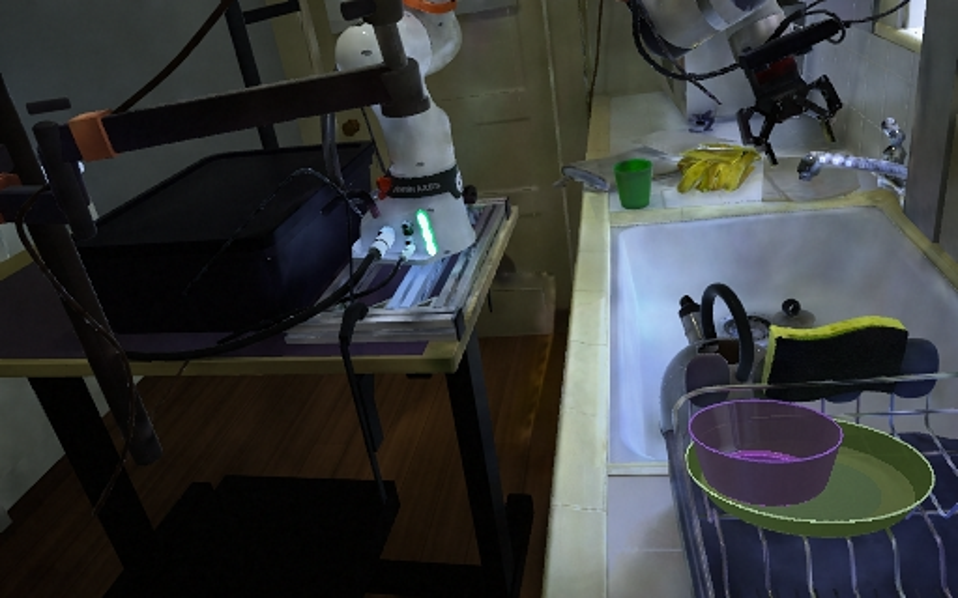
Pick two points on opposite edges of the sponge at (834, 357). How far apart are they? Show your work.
True size ≈ 5.1 cm
Edges: (833, 323), (836, 379)
Apparent size = √((836 − 833)² + (379 − 323)²) = 56 px
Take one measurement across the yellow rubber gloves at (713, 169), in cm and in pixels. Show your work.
True size ≈ 15.1 cm
Edges: (679, 169), (754, 169)
Apparent size = 754 − 679 = 75 px
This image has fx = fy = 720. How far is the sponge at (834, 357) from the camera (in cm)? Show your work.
Distance = focal length × true size ÷ apparent size = 720 × 5.1 ÷ 56 = 65.6 cm
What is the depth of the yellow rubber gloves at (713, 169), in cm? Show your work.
Distance = focal length × true size ÷ apparent size = 720 × 15.1 ÷ 75 = 145.0 cm
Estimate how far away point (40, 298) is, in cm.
143.3
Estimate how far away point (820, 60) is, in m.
1.727
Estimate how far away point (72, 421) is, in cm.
163.8
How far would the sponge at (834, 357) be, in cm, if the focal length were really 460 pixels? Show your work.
Distance = focal length × true size ÷ apparent size = 460 × 5.1 ÷ 56 = 41.9 cm
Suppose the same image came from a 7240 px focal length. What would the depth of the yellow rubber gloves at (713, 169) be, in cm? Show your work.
Distance = focal length × true size ÷ apparent size = 7240 × 15.1 ÷ 75 = 1457.7 cm
